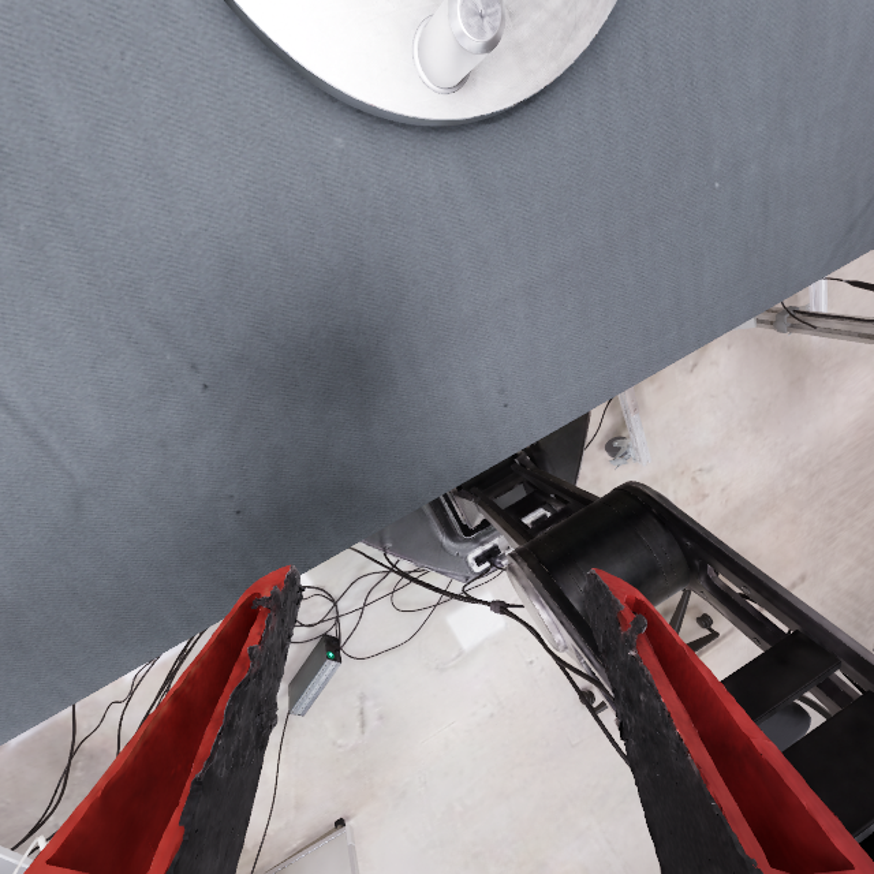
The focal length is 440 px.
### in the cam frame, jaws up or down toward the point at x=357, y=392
Direction: up.

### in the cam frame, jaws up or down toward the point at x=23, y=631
Direction: down.

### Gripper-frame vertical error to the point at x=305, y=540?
You'd move 2.9 centimeters down.

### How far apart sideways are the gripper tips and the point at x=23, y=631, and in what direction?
14.3 centimeters left or so.

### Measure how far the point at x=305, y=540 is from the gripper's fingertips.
The point at x=305, y=540 is 8.6 centimeters away.

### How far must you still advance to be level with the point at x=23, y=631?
About 3.0 centimeters along the axis.

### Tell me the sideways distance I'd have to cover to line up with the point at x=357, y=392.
Probably 3.1 centimeters left.

